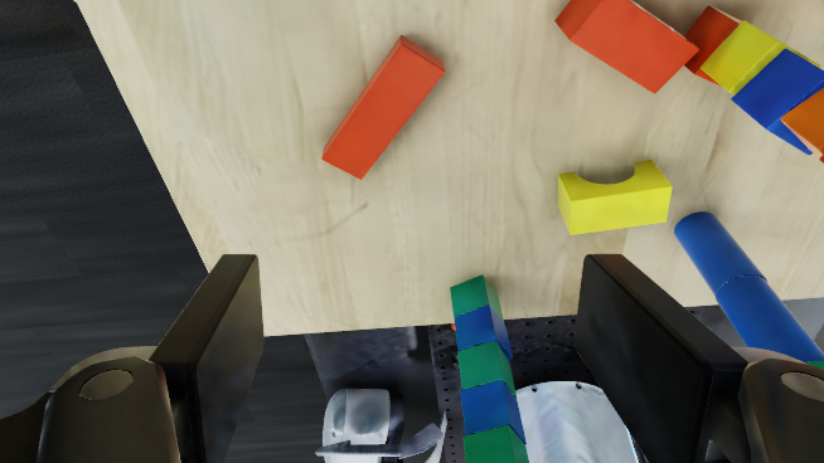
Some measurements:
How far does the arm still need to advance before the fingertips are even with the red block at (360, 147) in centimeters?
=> Around 21cm.
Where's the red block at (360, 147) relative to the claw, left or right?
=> Left.
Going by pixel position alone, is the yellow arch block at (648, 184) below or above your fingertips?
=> Above.
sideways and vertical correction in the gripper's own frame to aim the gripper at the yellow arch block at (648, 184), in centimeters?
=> Right: 16cm / down: 3cm.
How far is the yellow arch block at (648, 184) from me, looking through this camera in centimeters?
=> Around 31cm.
